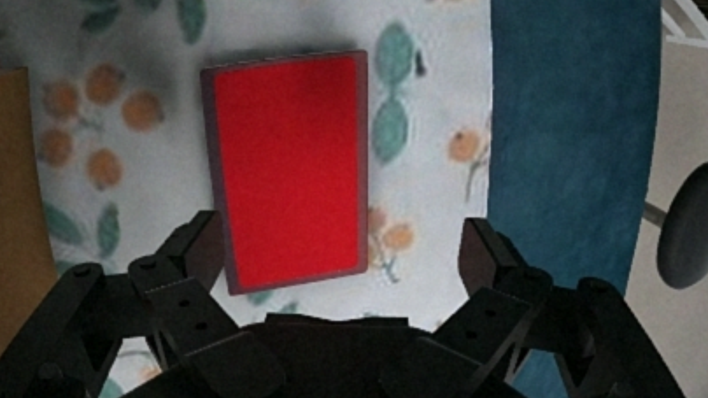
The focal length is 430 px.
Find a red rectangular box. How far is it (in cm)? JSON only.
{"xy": [316, 125], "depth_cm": 20.9}
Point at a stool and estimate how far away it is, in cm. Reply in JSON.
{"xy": [679, 255], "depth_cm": 72.8}
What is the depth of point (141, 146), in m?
0.208
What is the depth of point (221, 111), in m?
0.196
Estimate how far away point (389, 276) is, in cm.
27.4
